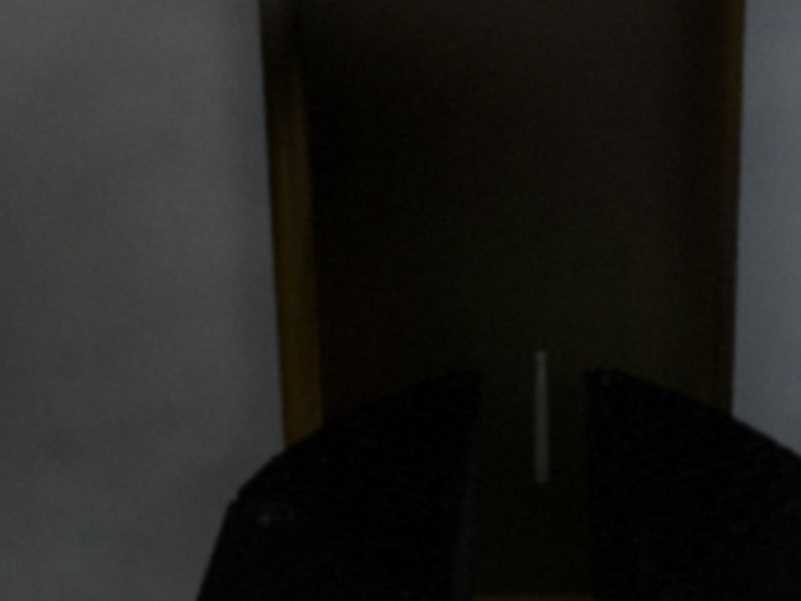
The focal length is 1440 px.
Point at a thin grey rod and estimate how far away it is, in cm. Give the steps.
Position in the image: (544, 433)
Edges: (541, 351), (541, 482)
Size in the image = 482 - 351 = 131 px
True size ≈ 2.2 cm
Distance = focal length · true size / size in the image = 1440 · 2.2 / 131 = 24.2 cm
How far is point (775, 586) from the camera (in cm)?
14.2
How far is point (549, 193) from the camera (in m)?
0.215
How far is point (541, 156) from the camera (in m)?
0.214
